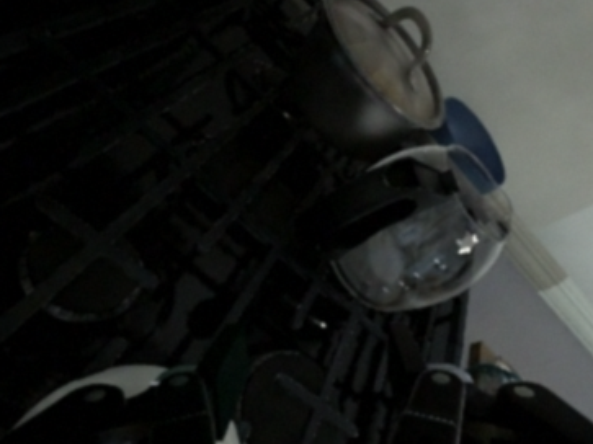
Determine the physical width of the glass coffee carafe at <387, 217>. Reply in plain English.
The width of the glass coffee carafe at <387, 217> is 179 millimetres.
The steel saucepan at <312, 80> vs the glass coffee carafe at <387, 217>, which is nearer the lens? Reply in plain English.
Of the steel saucepan at <312, 80> and the glass coffee carafe at <387, 217>, the shallower in depth is the glass coffee carafe.
